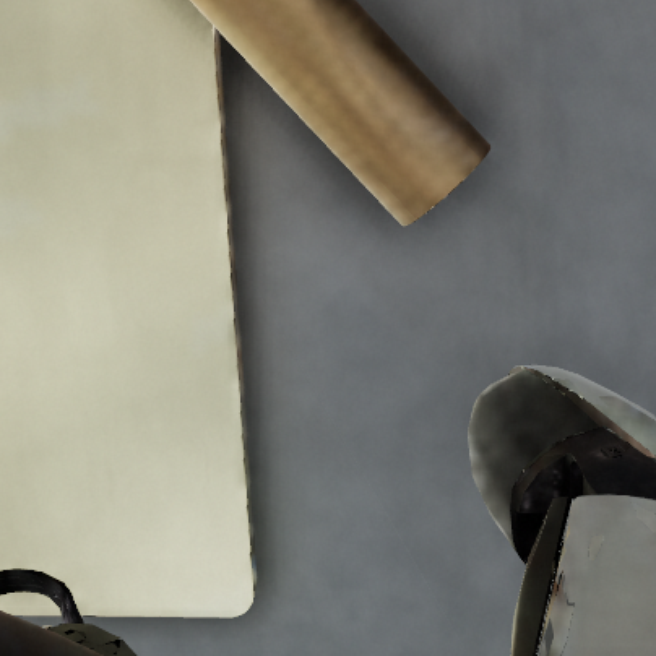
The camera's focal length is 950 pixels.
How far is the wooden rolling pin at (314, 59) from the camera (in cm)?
19.8
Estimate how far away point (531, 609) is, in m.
0.110
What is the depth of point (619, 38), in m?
0.223
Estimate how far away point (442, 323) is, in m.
0.243
